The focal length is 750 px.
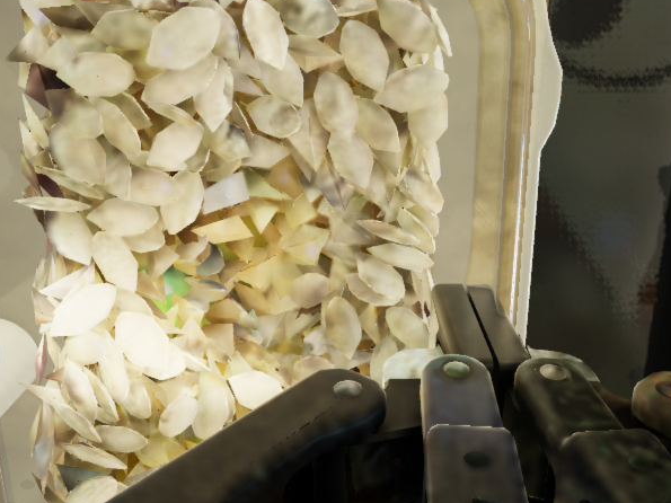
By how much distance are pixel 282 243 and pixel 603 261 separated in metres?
0.142

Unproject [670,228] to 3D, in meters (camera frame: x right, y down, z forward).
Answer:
(0.128, -0.009, 0.284)

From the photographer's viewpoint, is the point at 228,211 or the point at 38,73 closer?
the point at 38,73

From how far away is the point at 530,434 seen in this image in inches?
4.87

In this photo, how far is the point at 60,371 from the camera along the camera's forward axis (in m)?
0.200

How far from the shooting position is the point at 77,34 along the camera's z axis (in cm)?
16.9

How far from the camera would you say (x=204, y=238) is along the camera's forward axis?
208 millimetres

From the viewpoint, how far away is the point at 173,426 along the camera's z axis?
199 mm

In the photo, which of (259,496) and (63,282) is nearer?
(259,496)

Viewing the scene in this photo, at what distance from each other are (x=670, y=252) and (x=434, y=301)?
16.8 centimetres

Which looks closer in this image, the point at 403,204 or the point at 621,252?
the point at 403,204

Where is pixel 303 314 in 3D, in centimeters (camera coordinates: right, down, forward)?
(-0.9, 1.8, 22.3)

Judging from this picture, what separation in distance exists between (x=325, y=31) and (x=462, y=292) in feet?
0.214

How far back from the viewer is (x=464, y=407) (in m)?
0.114

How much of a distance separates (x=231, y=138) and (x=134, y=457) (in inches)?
3.71

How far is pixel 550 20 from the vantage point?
263 millimetres

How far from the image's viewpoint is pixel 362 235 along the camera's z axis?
7.87 inches

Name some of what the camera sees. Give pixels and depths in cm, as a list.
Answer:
- seeds (301, 188): 19.9 cm
